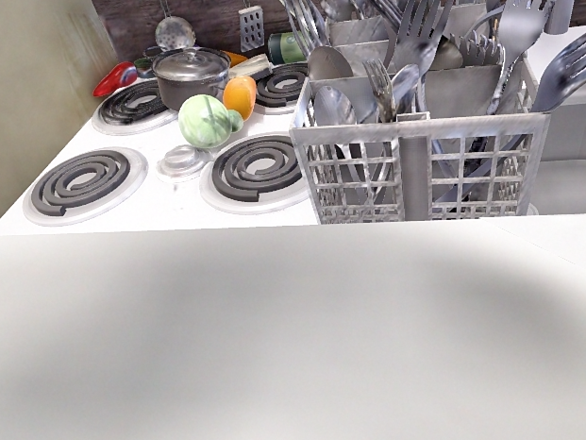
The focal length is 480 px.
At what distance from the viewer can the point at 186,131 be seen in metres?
0.477

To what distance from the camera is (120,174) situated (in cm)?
47.7

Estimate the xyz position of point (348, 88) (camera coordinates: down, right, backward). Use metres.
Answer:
(-0.087, 0.037, -0.316)

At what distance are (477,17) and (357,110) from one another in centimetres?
14.0

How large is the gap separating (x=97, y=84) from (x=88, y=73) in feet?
0.069

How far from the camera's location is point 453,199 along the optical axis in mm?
315

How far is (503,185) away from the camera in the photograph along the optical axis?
1.096 feet

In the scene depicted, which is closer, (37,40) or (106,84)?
(37,40)

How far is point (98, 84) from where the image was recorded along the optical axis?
62.3cm

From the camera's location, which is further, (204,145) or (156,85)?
(156,85)

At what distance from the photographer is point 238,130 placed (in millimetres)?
503

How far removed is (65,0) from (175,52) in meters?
0.146

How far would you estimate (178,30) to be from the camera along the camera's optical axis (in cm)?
61.6

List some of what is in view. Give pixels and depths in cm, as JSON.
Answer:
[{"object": "pale green toy vegetable", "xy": [206, 120], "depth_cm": 46.9}, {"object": "silver fork", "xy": [388, 107], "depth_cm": 24.9}]

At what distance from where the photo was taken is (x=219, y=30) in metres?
0.633

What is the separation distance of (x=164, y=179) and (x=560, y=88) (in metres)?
0.354

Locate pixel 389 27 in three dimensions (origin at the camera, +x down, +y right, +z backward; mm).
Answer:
(-132, 66, -326)

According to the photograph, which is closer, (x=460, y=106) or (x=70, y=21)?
(x=460, y=106)
